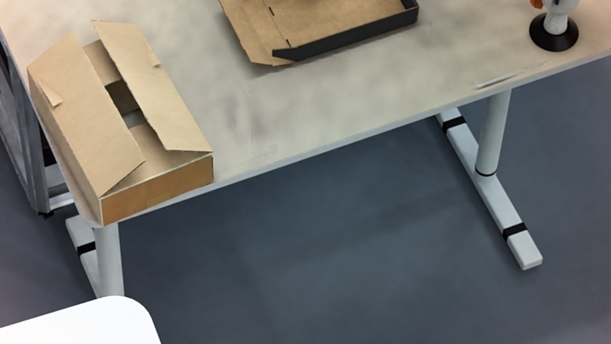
Prompt: Longest visible extent of the cardboard box at x=151, y=135, in m?
Response: 0.39 m.

Prompt: Find the true width of the cardboard box at x=151, y=135. (Unit: m)
Response: 0.26 m.

Prompt: Can you tell how far the cardboard box at x=151, y=135 is from the camera, in m?
Response: 3.98 m.

